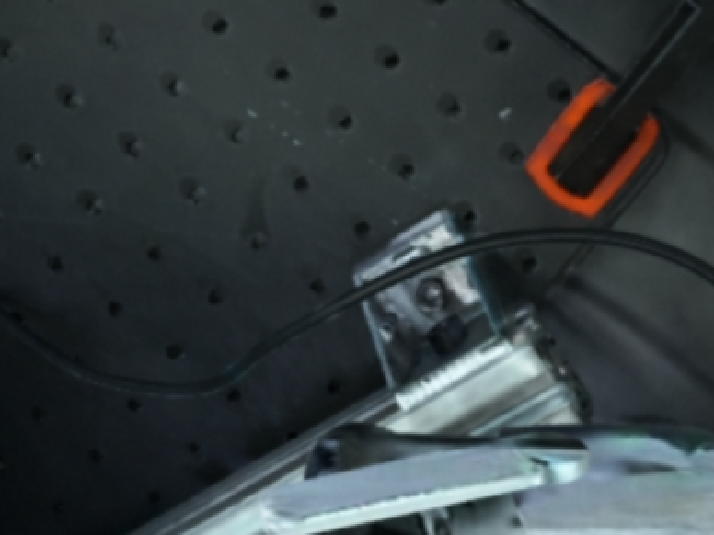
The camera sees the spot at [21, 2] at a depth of 36.6 centimeters.
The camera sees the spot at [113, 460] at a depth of 40.5 centimeters.
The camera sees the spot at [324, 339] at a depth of 37.9 centimeters.
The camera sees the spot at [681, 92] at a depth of 34.9 centimeters.
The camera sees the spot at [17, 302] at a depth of 39.5 centimeters.
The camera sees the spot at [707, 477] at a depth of 25.6 centimeters.
